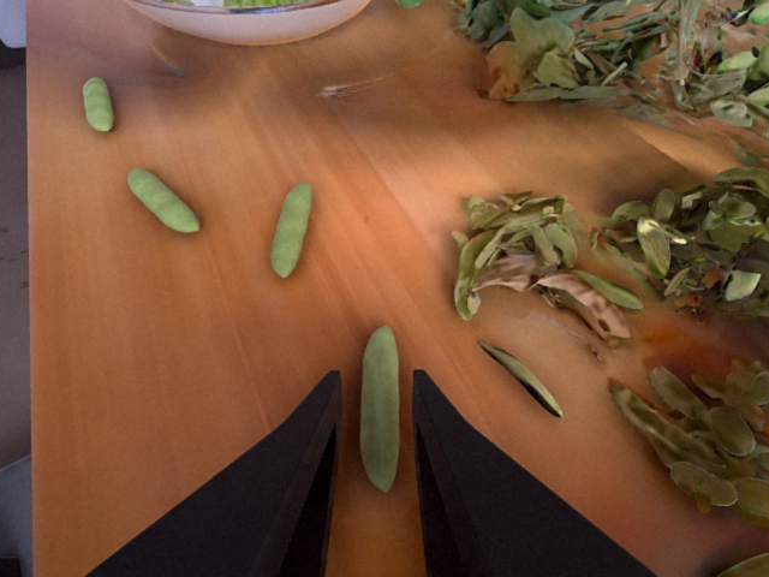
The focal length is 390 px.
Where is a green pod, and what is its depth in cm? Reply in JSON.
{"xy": [374, 444], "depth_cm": 11.9}
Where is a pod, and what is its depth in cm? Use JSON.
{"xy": [293, 231], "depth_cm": 16.6}
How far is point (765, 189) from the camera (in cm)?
13.8
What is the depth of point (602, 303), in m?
0.123
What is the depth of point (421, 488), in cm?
9.6
